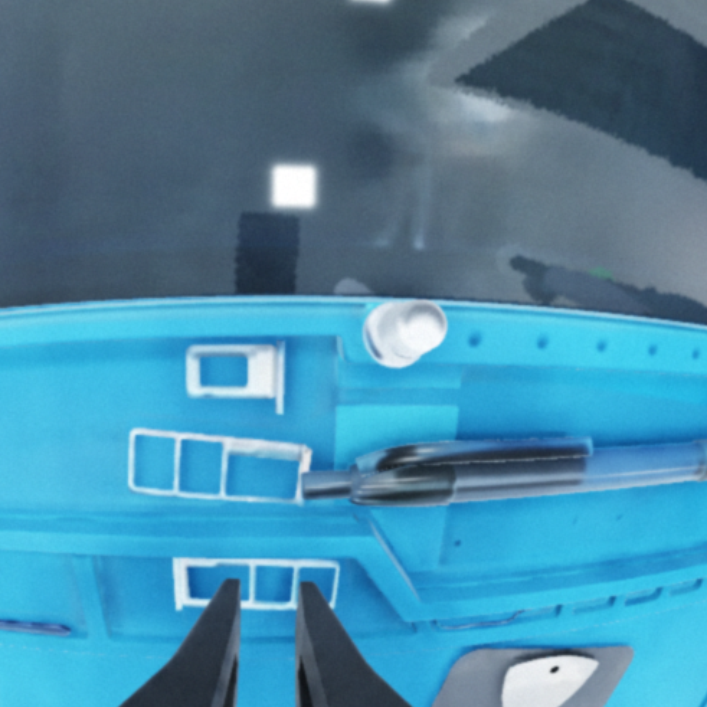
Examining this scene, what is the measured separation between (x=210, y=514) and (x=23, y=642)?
0.07 metres

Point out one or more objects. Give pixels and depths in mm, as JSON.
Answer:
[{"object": "ballpoint pen", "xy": [496, 478], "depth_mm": 104}, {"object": "white prying pick", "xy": [530, 689], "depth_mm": 129}, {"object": "long sim tray", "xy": [244, 445], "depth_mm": 104}, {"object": "prying card", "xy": [481, 690], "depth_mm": 128}]

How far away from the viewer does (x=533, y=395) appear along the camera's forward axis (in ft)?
0.38

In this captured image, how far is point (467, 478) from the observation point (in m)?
0.10

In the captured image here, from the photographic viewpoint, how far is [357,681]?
0.06m

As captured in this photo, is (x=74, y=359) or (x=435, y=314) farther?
(x=74, y=359)

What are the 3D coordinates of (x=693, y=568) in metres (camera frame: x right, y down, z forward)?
(0.102, 0.057, 0.125)

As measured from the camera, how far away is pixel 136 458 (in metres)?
0.10

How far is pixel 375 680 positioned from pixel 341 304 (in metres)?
0.06

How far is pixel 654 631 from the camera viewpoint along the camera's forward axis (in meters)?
0.14

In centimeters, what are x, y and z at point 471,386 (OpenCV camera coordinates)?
(2.5, 0.7, 11.2)

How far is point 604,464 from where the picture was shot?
109mm

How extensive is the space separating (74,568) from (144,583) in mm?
17

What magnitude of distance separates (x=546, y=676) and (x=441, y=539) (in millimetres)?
64

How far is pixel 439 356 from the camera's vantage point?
100mm

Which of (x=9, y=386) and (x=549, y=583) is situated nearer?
(x=9, y=386)

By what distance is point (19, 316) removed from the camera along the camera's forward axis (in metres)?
0.09

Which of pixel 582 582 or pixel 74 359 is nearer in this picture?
pixel 74 359
